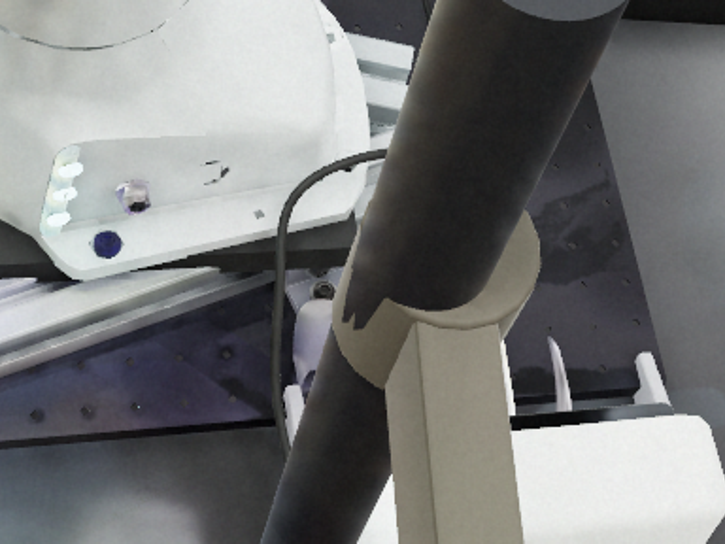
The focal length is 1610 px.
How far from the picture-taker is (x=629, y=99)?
0.982 metres

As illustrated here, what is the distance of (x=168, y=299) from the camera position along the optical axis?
837 mm

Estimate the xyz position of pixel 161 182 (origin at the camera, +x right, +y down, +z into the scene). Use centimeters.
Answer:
(-9.7, -4.3, 77.9)

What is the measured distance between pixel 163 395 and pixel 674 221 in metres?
0.321

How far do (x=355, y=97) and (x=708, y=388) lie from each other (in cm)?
25.5

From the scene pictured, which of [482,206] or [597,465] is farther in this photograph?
[597,465]

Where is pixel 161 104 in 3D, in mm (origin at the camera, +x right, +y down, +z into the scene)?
(-91, -76, 732)

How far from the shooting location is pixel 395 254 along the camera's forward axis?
386 mm

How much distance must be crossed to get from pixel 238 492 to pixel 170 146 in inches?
7.46

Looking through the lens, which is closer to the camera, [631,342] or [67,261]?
[67,261]

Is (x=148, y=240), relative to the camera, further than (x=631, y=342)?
No

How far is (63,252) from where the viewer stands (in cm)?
78.4

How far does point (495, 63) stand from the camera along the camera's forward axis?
0.310 m

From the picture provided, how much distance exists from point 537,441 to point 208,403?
184mm

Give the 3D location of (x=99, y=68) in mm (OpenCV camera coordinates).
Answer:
(-114, -88, 698)

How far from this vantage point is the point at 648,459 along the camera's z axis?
0.748m

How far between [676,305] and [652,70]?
16.0 cm

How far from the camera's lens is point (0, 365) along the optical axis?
806mm

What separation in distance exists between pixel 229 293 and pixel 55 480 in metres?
0.133

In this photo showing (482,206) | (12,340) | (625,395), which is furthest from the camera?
(625,395)

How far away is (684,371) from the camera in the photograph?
90.3 cm

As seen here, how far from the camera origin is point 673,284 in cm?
92.7

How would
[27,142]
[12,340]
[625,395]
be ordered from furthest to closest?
1. [625,395]
2. [12,340]
3. [27,142]
